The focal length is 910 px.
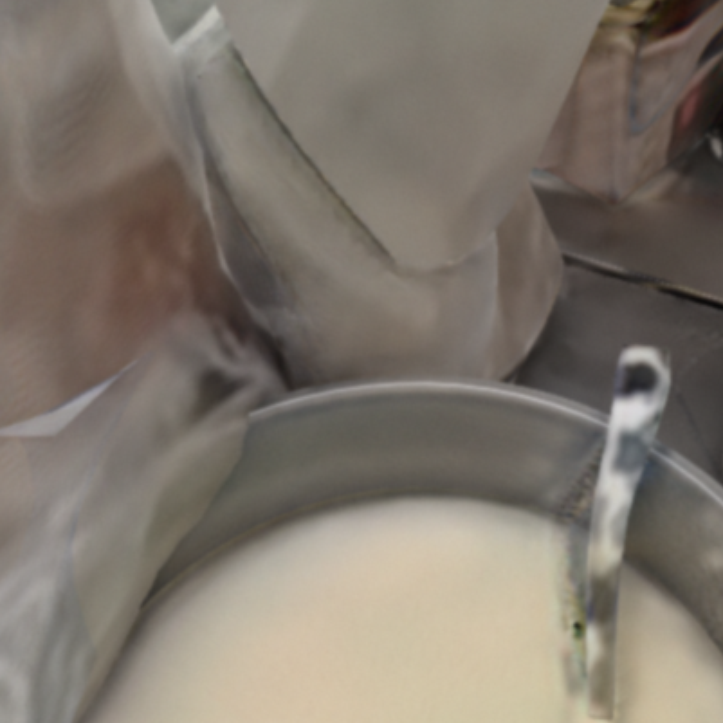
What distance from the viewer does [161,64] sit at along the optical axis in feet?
0.784

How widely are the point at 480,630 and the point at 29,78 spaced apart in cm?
19.9

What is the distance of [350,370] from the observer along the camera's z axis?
12.44 inches

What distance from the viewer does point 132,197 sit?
0.240 meters

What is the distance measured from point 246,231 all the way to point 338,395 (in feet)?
0.207

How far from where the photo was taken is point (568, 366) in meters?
0.401

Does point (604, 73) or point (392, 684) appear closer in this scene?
point (392, 684)

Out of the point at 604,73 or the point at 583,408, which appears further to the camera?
the point at 604,73

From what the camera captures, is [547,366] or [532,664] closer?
[532,664]

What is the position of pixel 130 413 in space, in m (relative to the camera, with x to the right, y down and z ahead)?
(-0.066, 0.015, 0.268)

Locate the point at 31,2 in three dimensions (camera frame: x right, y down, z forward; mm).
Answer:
(-63, -69, 174)

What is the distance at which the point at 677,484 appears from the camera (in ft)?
0.863

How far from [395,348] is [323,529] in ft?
0.217

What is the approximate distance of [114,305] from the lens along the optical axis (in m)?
0.245

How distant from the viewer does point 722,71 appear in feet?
1.563

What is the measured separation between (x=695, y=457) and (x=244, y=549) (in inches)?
7.07

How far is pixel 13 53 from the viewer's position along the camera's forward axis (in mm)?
170
